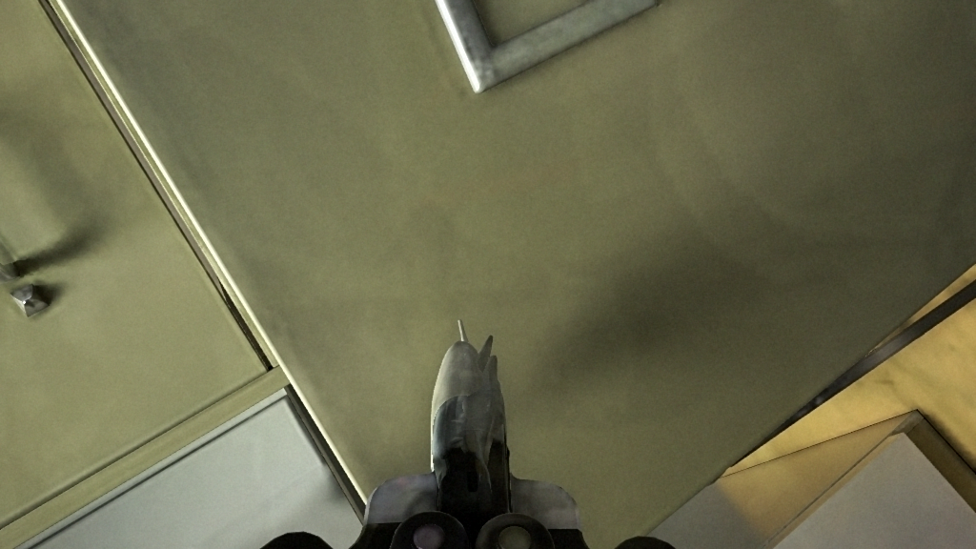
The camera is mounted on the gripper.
From the tips of the fingers, how far forward along the approach axis is the spot at (602,303)? Measure in centimetres.

2.2

How far are you from the spot at (876,151)? Measure from the fingertips. Measure in centimetres.

14.7

Which way, and how far, should the hand shift sideways to be centered on the spot at (602,303)? Measure in centimetres. Use signs: + is right.

+3.2

Going by the picture from the wrist, should the gripper shift up or shift down to point at the spot at (440,90)?

up

lateral offset of the spot at (440,90) from the gripper fingers? Measure in centimetres. Use signs: + is right.

-0.8

remaining end effector advance to the spot at (440,90)? Measure in centimetres.

2.3

